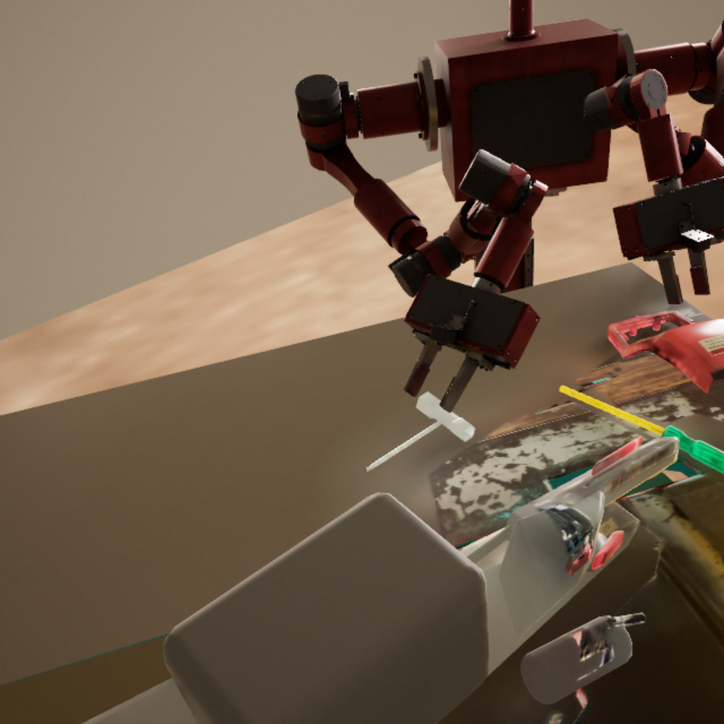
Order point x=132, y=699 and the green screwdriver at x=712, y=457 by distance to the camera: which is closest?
point x=132, y=699
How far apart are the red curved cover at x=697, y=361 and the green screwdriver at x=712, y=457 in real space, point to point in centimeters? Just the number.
12.4
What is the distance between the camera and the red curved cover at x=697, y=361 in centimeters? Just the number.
85.0
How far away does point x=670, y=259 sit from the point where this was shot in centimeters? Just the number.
98.1
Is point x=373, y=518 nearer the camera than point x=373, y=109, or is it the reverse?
point x=373, y=518
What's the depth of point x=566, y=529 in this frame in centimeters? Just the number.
59.1
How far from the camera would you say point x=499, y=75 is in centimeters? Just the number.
124.5
